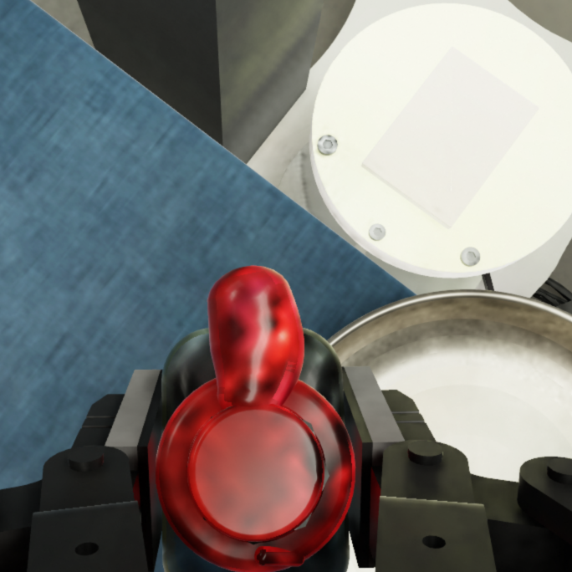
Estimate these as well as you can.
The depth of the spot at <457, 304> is 10.1 inches.
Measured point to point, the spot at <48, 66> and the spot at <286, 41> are 16.3 inches apart.
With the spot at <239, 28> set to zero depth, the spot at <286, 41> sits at 4.9 inches.
